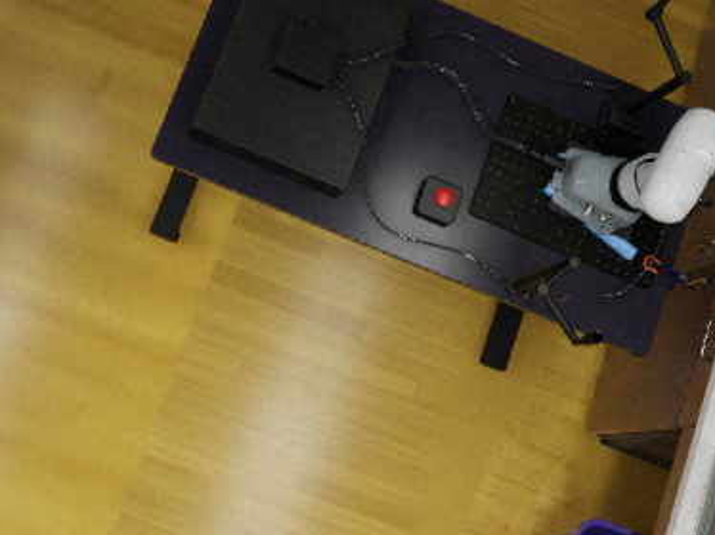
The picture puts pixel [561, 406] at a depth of 384 cm.
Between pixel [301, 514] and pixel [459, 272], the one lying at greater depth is pixel [301, 514].
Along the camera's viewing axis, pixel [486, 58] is 300 cm out.
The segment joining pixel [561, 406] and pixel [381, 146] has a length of 127 cm.
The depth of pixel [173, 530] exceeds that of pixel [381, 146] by 64 cm.
